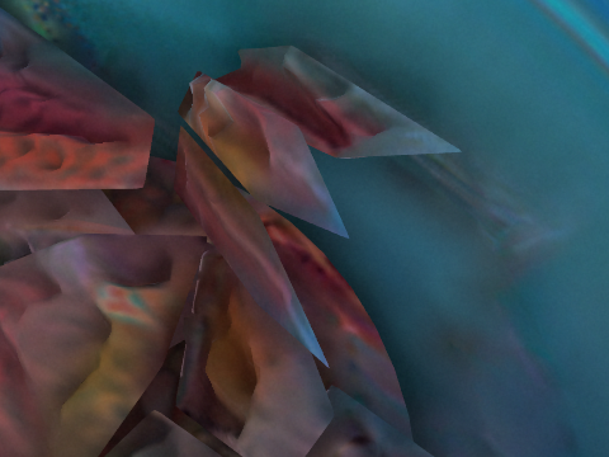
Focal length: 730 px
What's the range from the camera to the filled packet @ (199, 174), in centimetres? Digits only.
17.2
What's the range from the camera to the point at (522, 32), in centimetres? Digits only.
15.5
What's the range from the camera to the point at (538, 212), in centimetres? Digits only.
17.5
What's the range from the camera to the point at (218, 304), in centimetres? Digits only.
18.4
